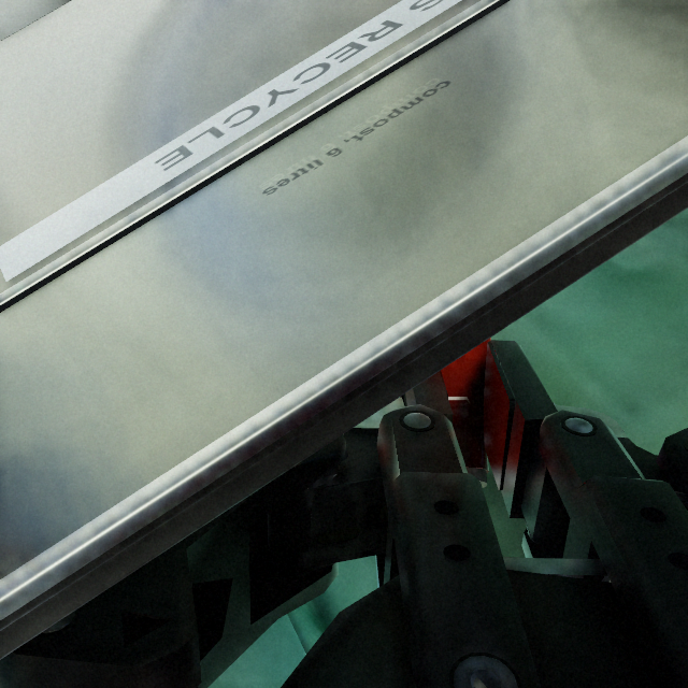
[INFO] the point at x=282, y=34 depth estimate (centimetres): 12.9
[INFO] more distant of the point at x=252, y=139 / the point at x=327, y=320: point at x=252, y=139
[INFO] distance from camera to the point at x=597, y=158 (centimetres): 7.0
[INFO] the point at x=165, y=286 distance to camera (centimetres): 8.4
